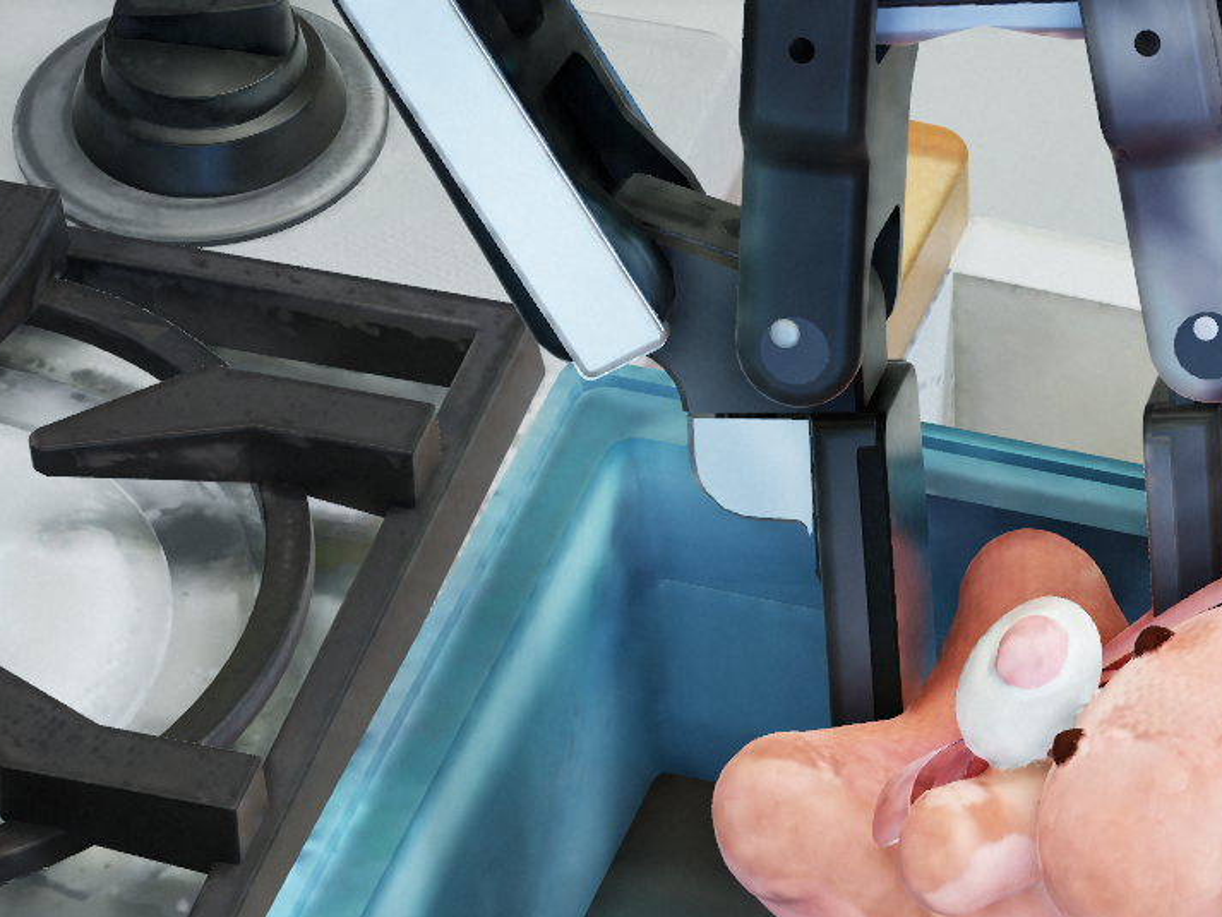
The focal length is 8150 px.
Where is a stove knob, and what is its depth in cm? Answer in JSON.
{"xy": [175, 125], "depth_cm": 107.9}
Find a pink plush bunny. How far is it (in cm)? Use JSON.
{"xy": [1041, 876], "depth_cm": 75.5}
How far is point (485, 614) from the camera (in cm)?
80.7
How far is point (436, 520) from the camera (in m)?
1.026
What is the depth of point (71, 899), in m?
0.997
